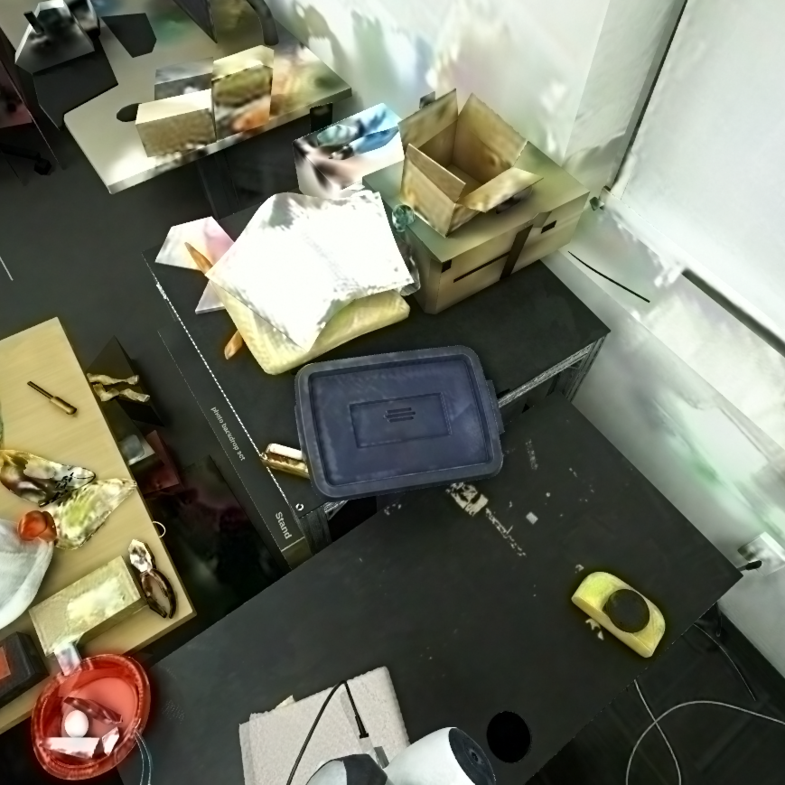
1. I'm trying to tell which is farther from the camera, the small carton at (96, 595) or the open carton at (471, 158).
The open carton
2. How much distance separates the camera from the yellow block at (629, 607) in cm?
100.8cm
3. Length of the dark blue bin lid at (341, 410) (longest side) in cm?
39.4cm
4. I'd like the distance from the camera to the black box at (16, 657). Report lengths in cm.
96.1cm
